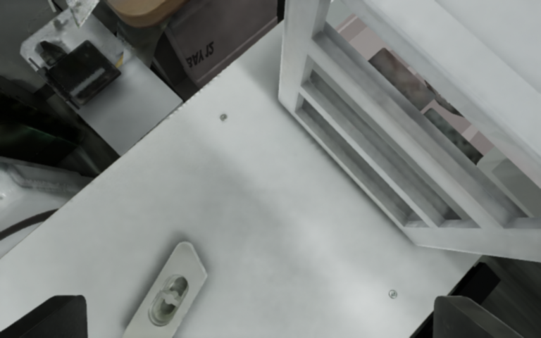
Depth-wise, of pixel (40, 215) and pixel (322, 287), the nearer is pixel (322, 287).
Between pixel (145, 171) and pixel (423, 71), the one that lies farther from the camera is pixel (145, 171).
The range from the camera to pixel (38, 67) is 77.4 centimetres.
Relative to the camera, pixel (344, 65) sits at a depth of 16.6 centimetres.
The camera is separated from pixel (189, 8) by 81.5 centimetres.
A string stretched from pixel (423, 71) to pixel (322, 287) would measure 20.3 centimetres.
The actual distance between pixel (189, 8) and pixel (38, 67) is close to 42.4 centimetres.
